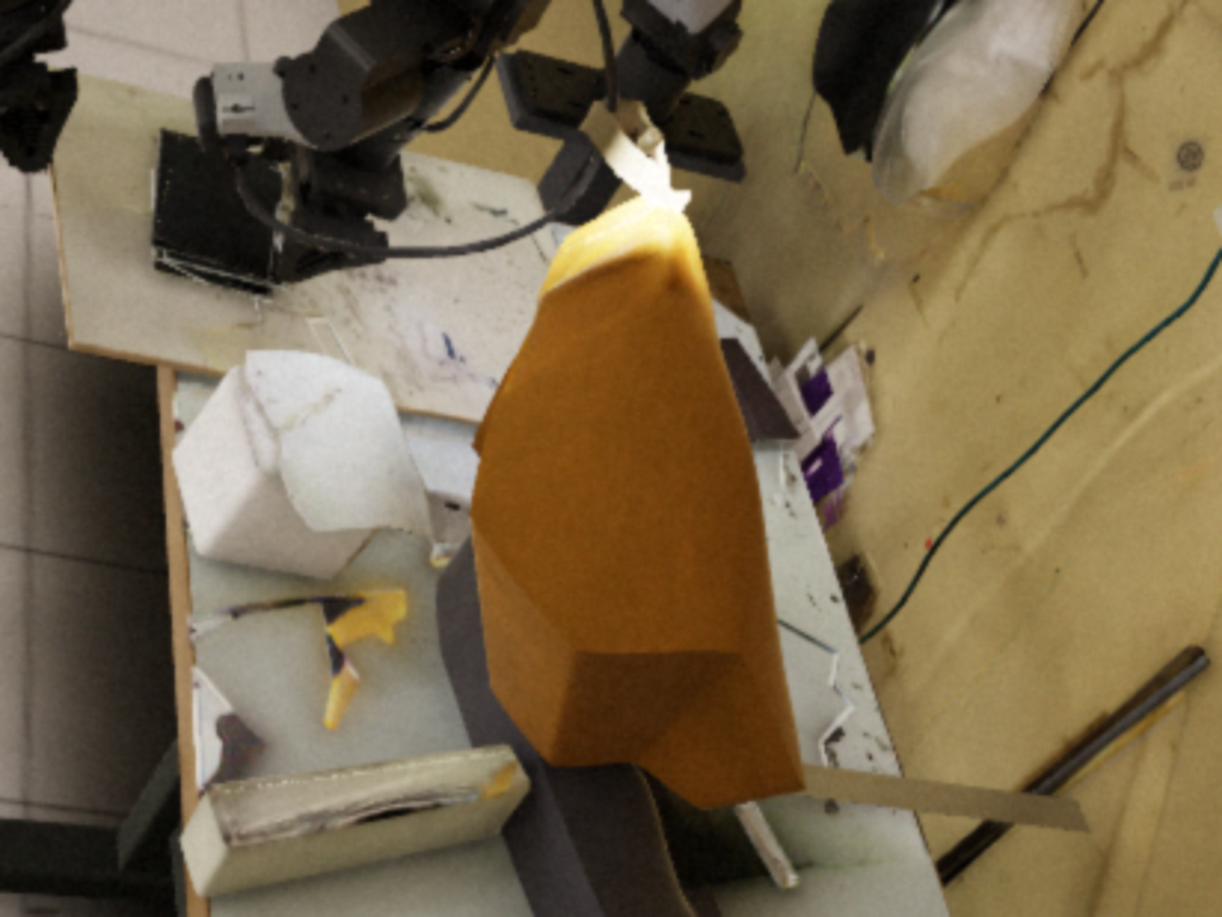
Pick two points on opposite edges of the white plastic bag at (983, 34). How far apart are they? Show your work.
True span ≈ 9.2 cm
Opposite edges: (946, 13), (1052, 74)
Span in pixels = √((1052 − 946)² + (74 − 13)²) = 122 px
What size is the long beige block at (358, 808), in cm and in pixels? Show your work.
True span ≈ 19.1 cm
Opposite edges: (180, 847), (524, 773)
Span in pixels = √((524 − 180)² + (847 − 773)²) = 352 px
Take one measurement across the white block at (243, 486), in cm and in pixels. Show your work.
True span ≈ 11.5 cm
Opposite edges: (193, 426), (319, 578)
Span in pixels = √((319 − 193)² + (578 − 426)²) = 197 px
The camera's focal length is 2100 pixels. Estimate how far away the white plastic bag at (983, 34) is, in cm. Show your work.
Depth = focal length × true span / span in pixels = 2100 × 9.2 / 122 = 158.4 cm
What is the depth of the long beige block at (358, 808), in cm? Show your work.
Depth = focal length × true span / span in pixels = 2100 × 19.1 / 352 = 113.9 cm
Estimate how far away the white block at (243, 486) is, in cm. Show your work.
Depth = focal length × true span / span in pixels = 2100 × 11.5 / 197 = 122.6 cm
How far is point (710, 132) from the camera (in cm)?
169.9
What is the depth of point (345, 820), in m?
1.062
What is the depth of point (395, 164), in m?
1.302
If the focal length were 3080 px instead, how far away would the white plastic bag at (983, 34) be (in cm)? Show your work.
Depth = focal length × true span / span in pixels = 3080 × 9.2 / 122 = 232.3 cm
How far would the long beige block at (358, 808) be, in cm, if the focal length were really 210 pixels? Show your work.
Depth = focal length × true span / span in pixels = 210 × 19.1 / 352 = 11.4 cm
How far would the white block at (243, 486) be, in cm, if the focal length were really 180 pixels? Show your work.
Depth = focal length × true span / span in pixels = 180 × 11.5 / 197 = 10.5 cm
